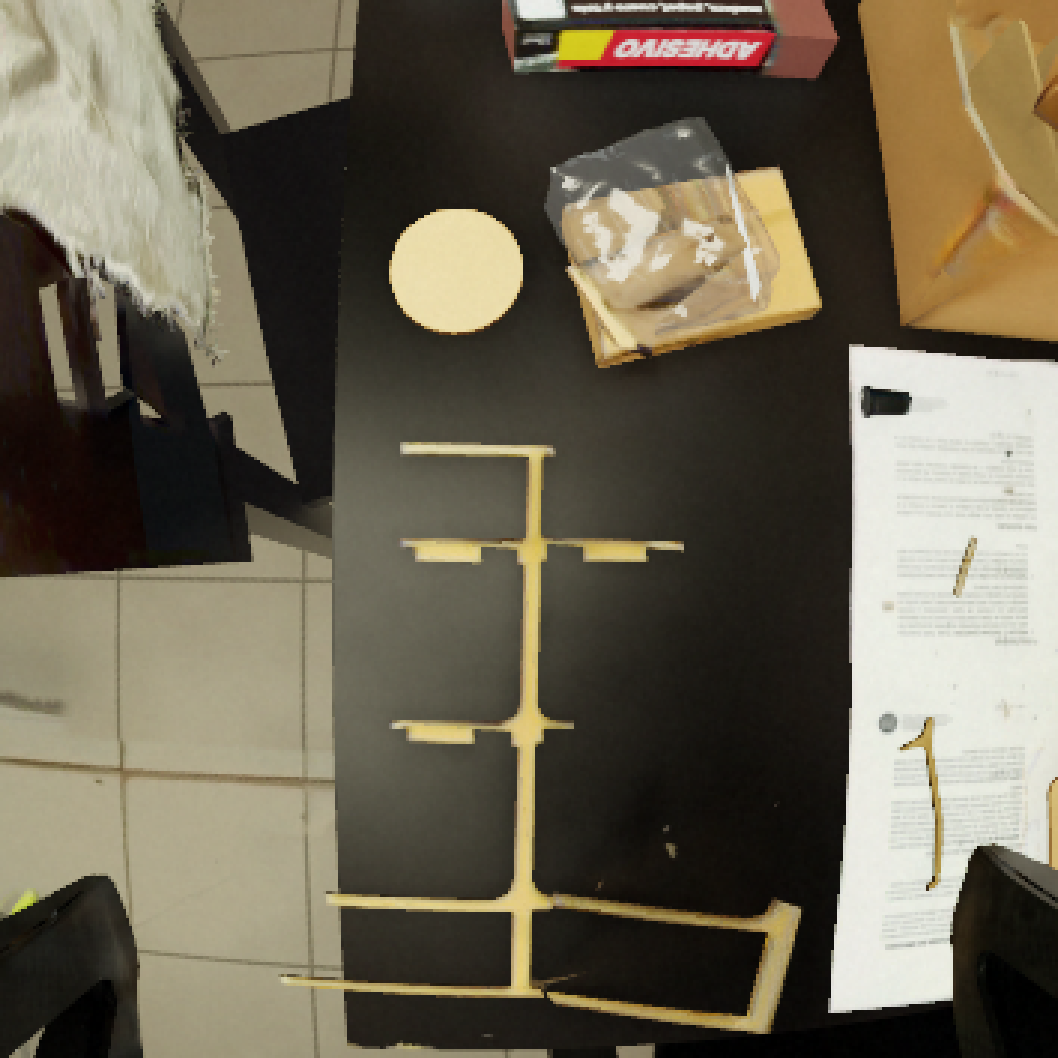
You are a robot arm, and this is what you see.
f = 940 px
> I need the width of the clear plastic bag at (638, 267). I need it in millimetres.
About 72 mm, judging by the image.
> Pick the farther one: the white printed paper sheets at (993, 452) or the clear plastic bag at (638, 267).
Farther: the white printed paper sheets
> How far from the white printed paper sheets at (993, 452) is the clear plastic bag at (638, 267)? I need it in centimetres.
Roughly 19.1 cm.
